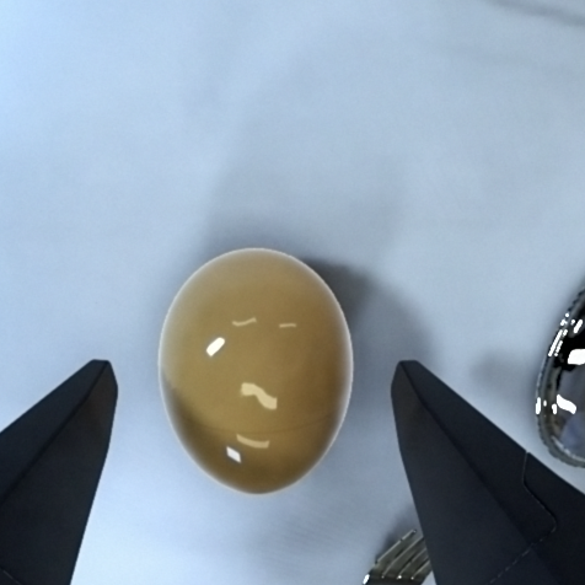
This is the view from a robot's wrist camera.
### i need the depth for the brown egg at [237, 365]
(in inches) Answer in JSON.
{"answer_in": 3.7}

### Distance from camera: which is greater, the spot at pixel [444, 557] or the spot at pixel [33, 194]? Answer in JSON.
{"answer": "spot at pixel [33, 194]"}

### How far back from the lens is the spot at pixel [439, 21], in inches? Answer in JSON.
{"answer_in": 4.5}

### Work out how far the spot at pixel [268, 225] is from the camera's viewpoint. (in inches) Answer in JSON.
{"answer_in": 5.1}

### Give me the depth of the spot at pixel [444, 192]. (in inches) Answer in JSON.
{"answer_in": 5.1}

